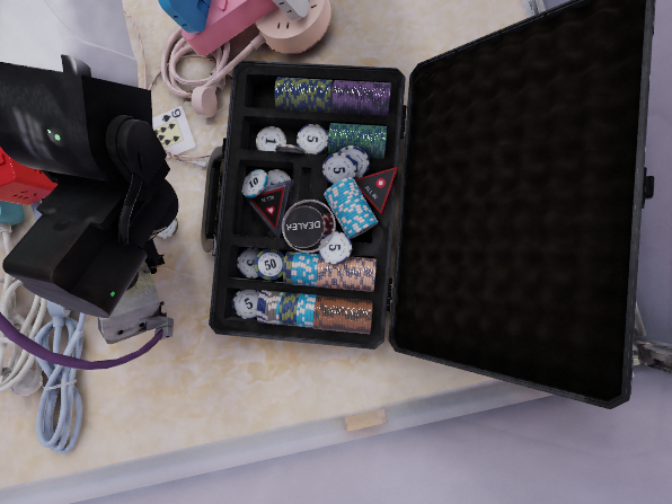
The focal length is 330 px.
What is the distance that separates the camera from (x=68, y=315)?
46.0 cm

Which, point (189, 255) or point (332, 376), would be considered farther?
point (189, 255)

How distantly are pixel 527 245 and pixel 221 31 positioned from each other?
0.449m

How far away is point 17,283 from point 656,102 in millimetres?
825

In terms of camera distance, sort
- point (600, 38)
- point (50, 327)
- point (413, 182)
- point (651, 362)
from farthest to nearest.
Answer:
point (50, 327) → point (651, 362) → point (413, 182) → point (600, 38)

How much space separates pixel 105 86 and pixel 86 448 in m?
0.502

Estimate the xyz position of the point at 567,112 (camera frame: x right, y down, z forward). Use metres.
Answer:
(0.199, -0.119, 0.282)

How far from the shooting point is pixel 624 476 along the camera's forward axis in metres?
0.250

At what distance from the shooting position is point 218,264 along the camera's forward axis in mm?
396

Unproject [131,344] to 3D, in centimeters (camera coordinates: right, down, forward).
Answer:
(-28.9, 13.2, 46.2)

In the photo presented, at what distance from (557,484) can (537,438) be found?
0.071 meters

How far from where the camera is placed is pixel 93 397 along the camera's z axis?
46.1 centimetres

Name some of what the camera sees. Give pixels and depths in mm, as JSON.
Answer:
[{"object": "round dealer disc", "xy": [299, 222], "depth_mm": 385}, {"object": "round pale pink socket", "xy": [282, 28], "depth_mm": 435}, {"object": "green poker chip roll", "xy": [378, 136], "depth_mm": 378}, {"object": "blue poker chip roll", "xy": [363, 218], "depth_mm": 361}, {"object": "black poker chip case", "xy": [535, 279], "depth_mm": 285}]

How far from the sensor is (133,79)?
228 millimetres

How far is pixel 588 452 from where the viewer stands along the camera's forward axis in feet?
0.940

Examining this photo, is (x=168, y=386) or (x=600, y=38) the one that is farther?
(x=168, y=386)

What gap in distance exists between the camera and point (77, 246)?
222 mm

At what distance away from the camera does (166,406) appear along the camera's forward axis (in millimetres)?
450
